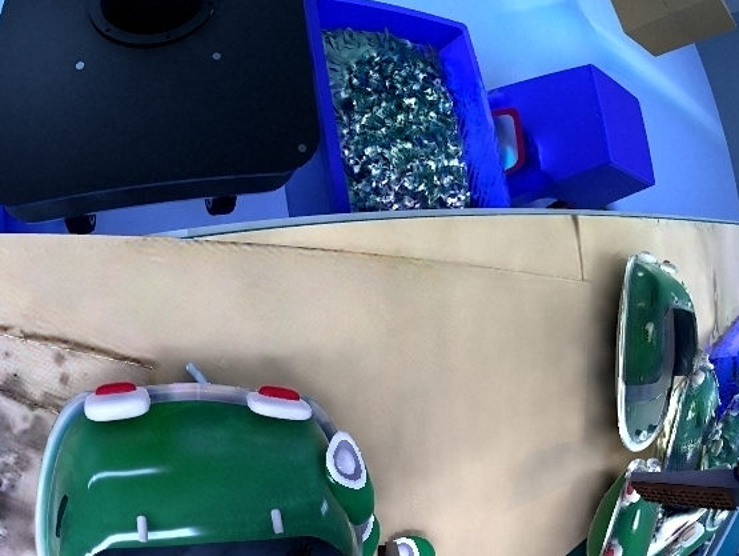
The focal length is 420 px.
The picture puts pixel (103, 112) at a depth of 17.1 inches.
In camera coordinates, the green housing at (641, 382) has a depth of 10.7 inches.
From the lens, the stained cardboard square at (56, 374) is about 5.3 inches away.
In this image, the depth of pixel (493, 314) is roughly 9.9 inches.
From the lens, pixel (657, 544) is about 9.5 inches away.
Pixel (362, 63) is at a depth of 31.5 inches.
